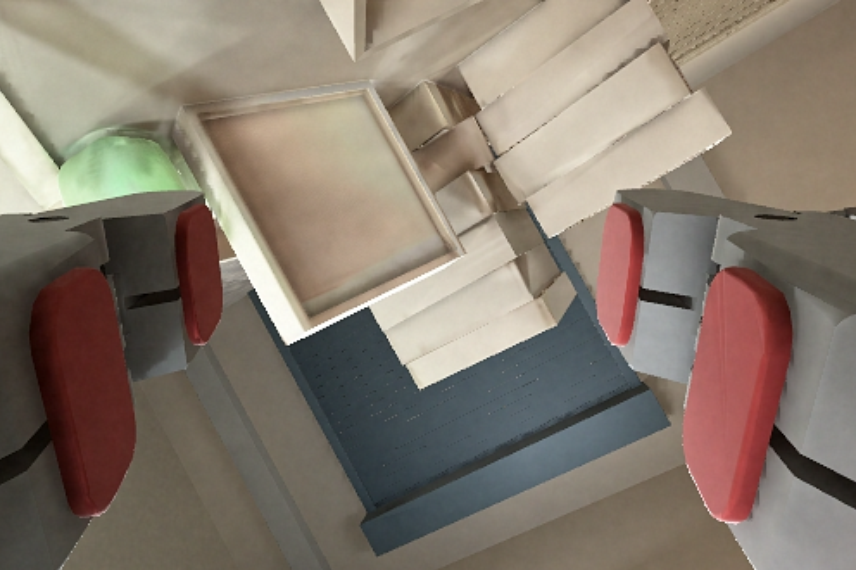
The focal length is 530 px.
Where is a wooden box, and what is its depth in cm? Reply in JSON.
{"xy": [359, 223], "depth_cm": 49.1}
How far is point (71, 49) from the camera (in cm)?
31.3
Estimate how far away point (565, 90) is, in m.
0.58
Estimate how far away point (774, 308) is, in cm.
5.8
